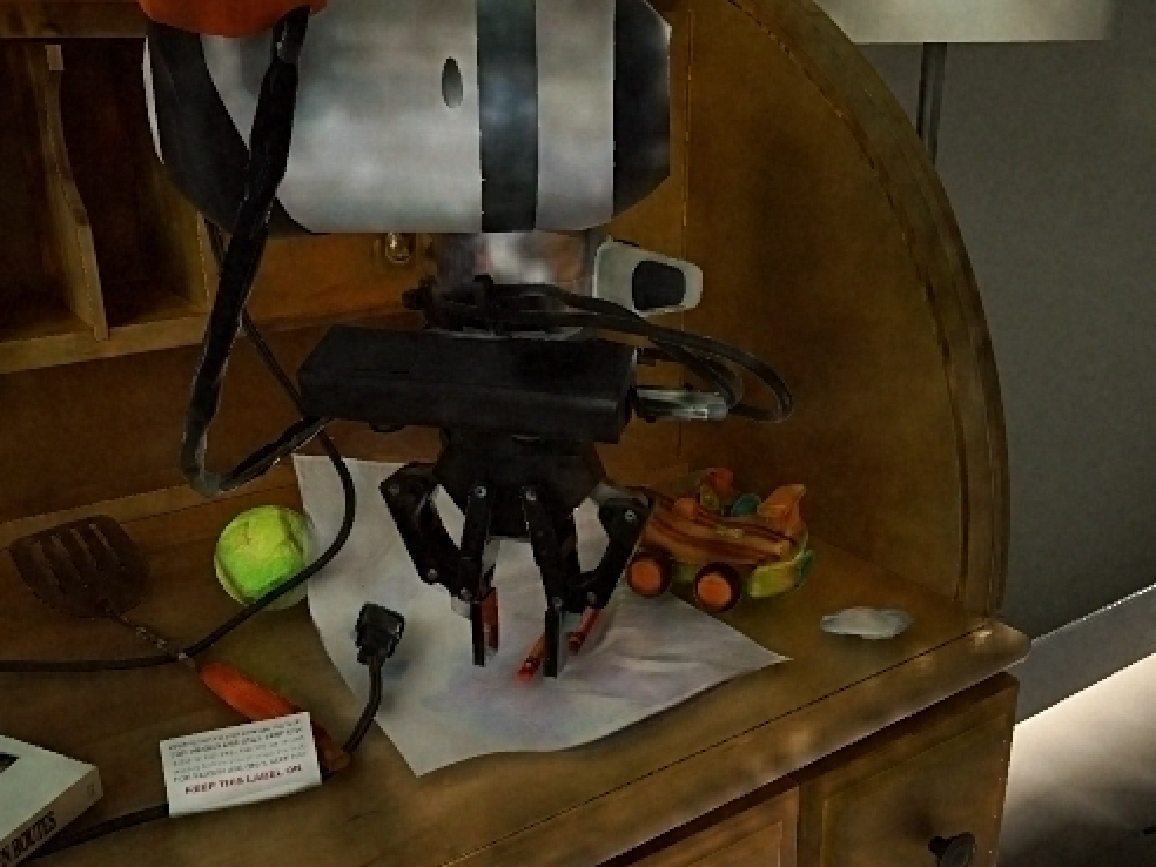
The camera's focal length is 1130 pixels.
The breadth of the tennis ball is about 6 centimeters.
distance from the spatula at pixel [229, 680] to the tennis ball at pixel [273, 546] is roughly 9 centimeters
